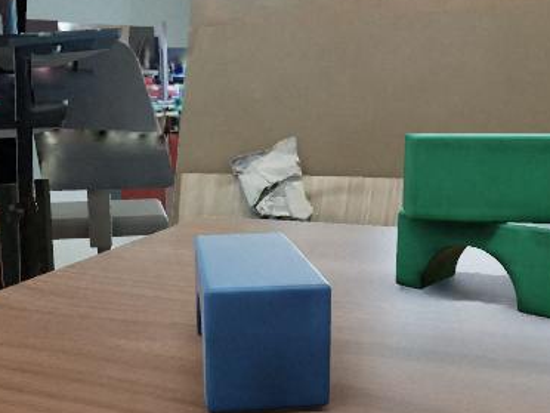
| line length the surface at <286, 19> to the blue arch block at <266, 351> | 32.5 centimetres |
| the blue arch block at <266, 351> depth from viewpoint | 13.4 centimetres |
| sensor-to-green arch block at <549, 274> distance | 19.8 centimetres |
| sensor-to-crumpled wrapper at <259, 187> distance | 40.4 centimetres |
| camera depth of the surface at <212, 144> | 42.8 centimetres |
